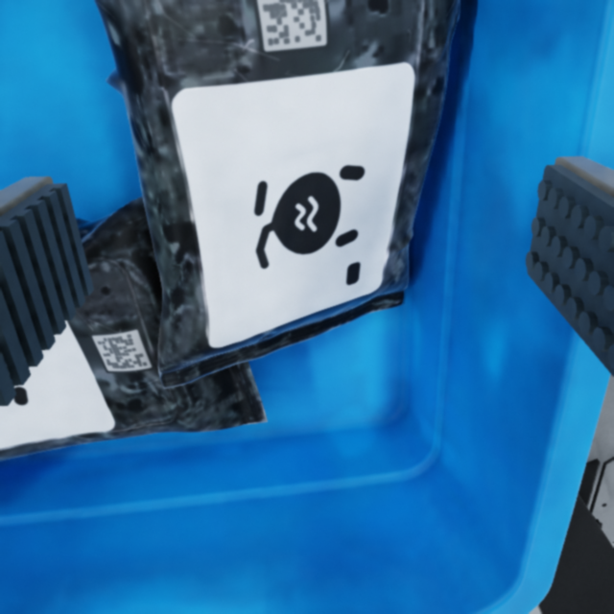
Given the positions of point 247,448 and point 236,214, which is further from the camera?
point 247,448

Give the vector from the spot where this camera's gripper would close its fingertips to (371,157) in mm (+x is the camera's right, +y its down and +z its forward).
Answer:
(16, -17, 29)

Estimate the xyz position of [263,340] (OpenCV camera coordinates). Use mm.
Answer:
(-13, 10, 167)

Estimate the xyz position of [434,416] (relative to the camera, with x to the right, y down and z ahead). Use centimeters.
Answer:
(4.5, 3.9, 19.2)

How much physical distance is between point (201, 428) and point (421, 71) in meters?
0.125

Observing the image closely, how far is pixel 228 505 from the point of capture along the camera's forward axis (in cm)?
19.9

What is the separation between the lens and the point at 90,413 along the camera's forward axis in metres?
0.170

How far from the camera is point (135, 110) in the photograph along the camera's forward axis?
0.355ft

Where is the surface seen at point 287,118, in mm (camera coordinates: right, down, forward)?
(-4, -40, 116)

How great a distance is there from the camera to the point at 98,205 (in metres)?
0.170

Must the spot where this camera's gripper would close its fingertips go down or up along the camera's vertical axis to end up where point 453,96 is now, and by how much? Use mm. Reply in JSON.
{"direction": "up", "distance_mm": 36}

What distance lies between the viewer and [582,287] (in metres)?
0.075

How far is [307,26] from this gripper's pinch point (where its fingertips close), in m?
0.036

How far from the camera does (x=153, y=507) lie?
20.0 centimetres

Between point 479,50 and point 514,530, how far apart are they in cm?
12.8

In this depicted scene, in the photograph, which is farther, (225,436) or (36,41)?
(225,436)

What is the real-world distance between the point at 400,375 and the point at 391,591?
0.248 ft

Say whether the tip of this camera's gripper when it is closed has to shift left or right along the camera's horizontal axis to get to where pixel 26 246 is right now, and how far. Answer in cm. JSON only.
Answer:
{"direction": "left", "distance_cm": 3.8}

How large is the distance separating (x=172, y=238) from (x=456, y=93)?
81 millimetres

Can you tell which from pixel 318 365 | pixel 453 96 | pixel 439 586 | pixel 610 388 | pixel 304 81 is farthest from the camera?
pixel 610 388

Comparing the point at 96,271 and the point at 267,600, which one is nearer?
the point at 96,271

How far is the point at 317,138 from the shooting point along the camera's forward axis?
12.1 centimetres

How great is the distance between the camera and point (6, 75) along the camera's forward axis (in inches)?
5.93

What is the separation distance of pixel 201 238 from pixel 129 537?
12.4cm

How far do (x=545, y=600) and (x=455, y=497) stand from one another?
643 millimetres

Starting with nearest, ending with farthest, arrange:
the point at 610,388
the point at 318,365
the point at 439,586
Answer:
1. the point at 439,586
2. the point at 318,365
3. the point at 610,388

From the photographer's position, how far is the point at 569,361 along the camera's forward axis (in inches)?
4.67
